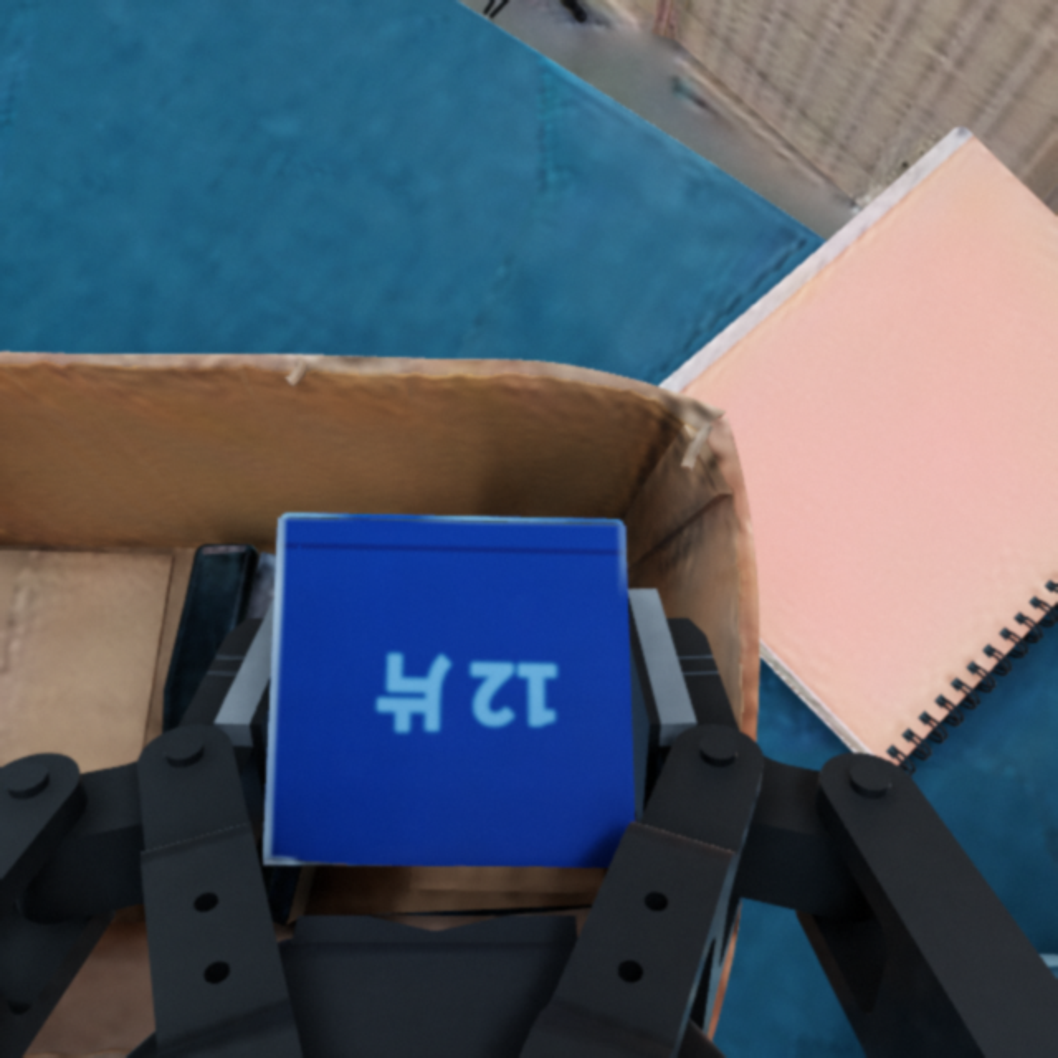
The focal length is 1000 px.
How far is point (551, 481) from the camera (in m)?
0.270
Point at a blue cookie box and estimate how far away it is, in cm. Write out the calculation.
Position in the image: (377, 676)
Opposite edges: (269, 688), (631, 693)
Size in pixels = sqrt((631 - 269)^2 + (693 - 688)^2) = 362 px
Real size: about 4.5 cm
Distance = focal length * real size / size in pixels = 1000 * 4.5 / 362 = 12.4 cm
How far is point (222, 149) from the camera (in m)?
0.390
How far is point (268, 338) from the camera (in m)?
0.369
